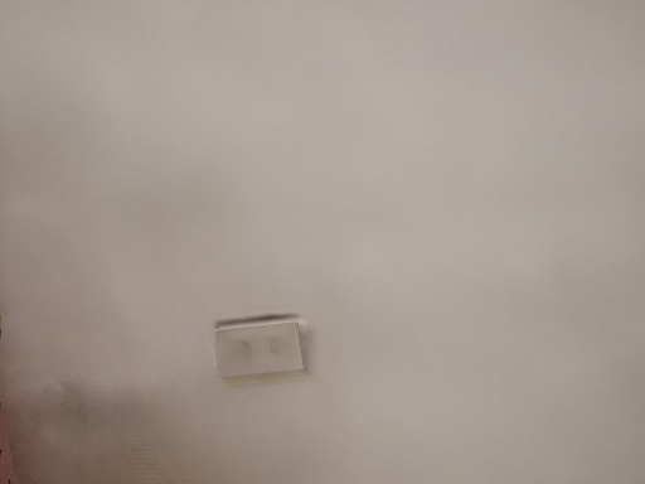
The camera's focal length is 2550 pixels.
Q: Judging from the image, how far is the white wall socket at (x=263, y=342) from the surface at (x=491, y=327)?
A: ~31 centimeters
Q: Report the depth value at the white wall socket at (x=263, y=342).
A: ~341 centimeters
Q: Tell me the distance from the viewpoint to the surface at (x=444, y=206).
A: ~334 centimeters
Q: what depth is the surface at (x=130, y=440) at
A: ~347 centimeters
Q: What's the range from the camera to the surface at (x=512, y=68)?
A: ~327 centimeters
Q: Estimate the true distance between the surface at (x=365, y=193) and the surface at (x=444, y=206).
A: ~10 centimeters
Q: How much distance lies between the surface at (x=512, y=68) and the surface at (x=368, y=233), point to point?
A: ~29 centimeters
